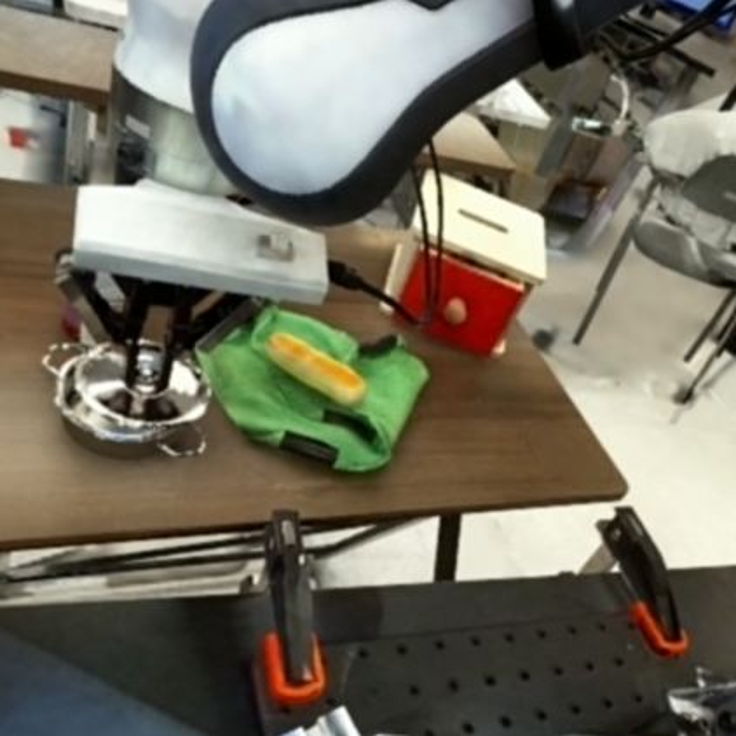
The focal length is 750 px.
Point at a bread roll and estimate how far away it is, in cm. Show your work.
Pixel: (293, 349)
Endpoints: (266, 340), (362, 396)
Span in the image = √((362 - 266)² + (396 - 340)²) = 111 px
Physical span ≈ 10.1 cm
Distance = focal length · physical span / span in the image = 750 · 10.1 / 111 = 68.2 cm
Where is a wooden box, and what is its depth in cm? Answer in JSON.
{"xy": [471, 225], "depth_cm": 79.6}
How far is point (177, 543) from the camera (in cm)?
136.5
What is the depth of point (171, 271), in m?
0.394
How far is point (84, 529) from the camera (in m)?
0.514
